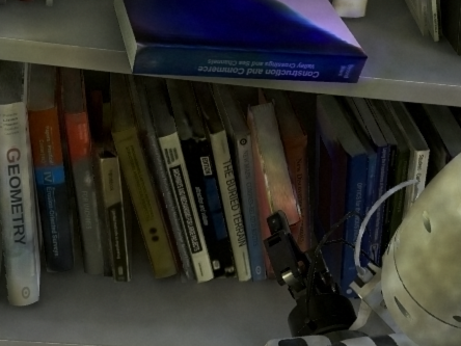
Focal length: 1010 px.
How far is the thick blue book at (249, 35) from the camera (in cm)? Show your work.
True span ≈ 23.5 cm
Edge pixels: (119, 27), (358, 42)
Span in pixels = √((358 - 119)² + (42 - 27)²) = 239 px
Distance = focal length × true span / span in pixels = 1010 × 23.5 / 239 = 99.3 cm
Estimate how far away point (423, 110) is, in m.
1.31
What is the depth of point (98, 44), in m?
0.98
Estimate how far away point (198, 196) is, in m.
1.26
